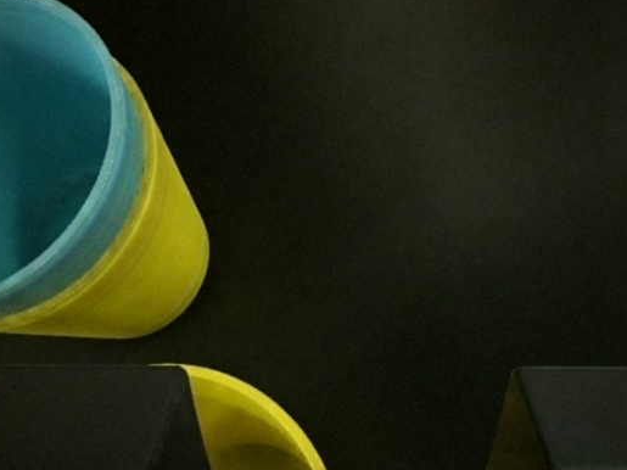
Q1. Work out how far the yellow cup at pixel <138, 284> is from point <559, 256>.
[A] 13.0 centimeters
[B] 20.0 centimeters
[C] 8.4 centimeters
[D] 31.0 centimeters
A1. A

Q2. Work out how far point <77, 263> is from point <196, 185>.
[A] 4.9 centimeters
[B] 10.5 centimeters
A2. B

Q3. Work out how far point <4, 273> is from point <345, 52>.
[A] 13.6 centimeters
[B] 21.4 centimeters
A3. A

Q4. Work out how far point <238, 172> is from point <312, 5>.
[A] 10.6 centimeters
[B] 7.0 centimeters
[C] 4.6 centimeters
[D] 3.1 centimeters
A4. B

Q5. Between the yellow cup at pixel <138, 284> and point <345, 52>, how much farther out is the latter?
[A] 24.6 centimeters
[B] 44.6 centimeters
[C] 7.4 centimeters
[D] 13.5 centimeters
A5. C

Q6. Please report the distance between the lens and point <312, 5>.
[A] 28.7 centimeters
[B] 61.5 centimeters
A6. A

